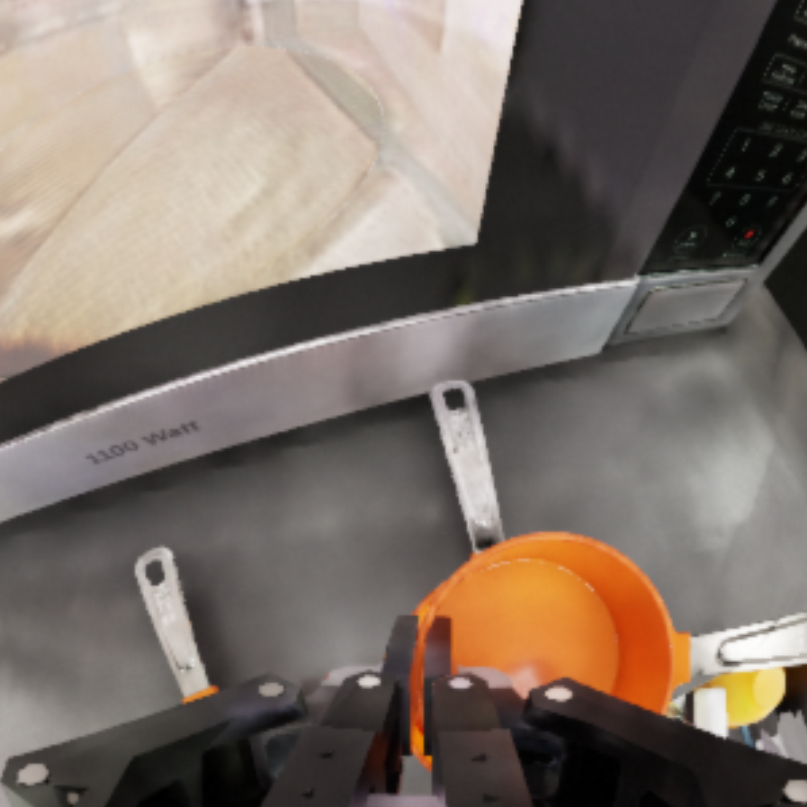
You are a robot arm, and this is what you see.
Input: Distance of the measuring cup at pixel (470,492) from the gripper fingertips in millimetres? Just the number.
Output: 74
